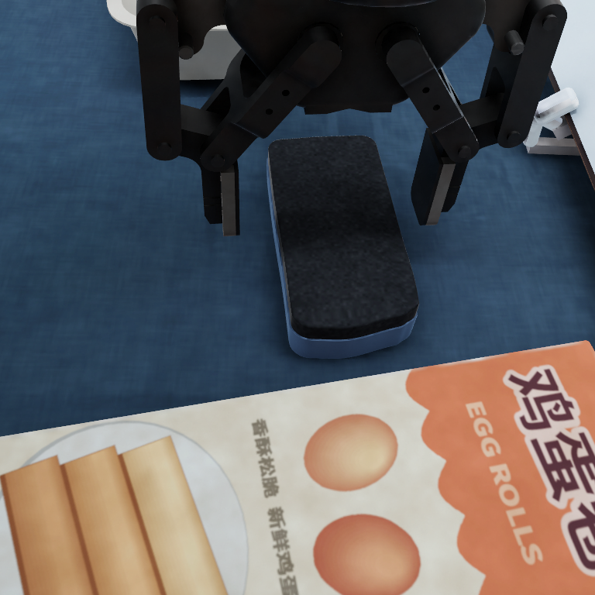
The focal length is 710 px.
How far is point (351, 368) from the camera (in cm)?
29.8
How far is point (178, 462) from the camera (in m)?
0.208
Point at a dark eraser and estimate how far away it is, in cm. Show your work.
Location: (338, 229)
Edge pixels: (276, 253), (402, 235)
Size in the image = √((402 − 276)² + (253 − 235)²) = 127 px
True size ≈ 5.6 cm
Depth = focal length × true size ÷ size in the image = 710 × 5.6 ÷ 127 = 31.3 cm
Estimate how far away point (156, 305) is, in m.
0.308
